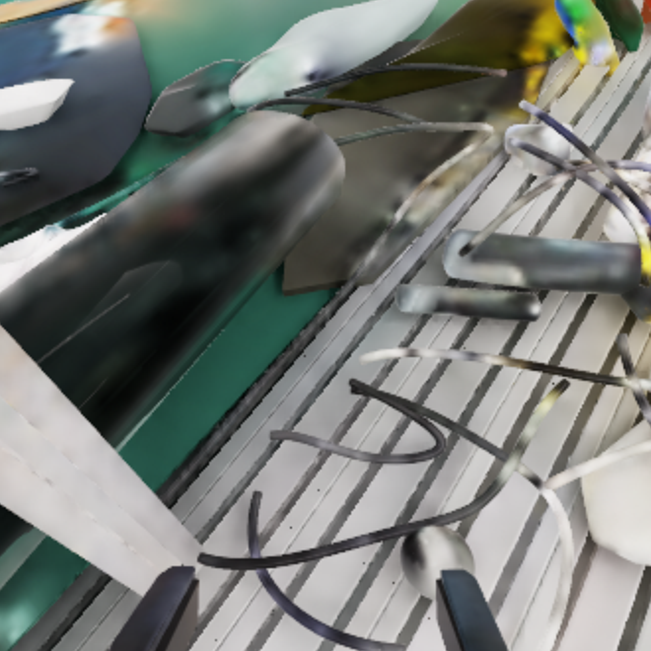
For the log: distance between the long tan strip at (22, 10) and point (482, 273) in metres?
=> 0.628
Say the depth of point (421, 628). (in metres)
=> 0.290
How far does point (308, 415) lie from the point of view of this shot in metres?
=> 0.348
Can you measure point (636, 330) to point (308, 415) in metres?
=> 0.209
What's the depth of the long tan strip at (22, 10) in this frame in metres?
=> 0.630
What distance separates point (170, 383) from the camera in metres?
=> 0.316
